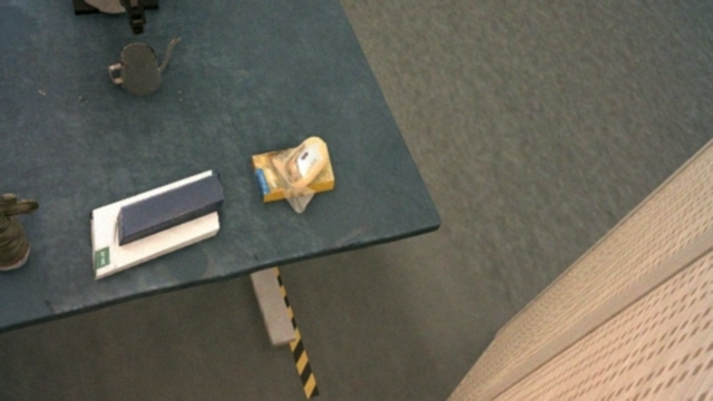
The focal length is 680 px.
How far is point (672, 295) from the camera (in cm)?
67.1
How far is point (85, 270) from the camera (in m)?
1.152
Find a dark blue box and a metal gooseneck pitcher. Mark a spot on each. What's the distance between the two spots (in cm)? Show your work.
Dark blue box: pixel (211, 211), depth ≈ 121.9 cm
Metal gooseneck pitcher: pixel (140, 82), depth ≈ 132.5 cm
Gap in the image plane ≈ 29.5 cm
Depth gap = 132.5 − 121.9 = 10.6 cm
Distance = √(gap in the image plane² + depth gap²) = √(29.5² + 10.6²) = 31.3 cm
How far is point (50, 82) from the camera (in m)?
1.326
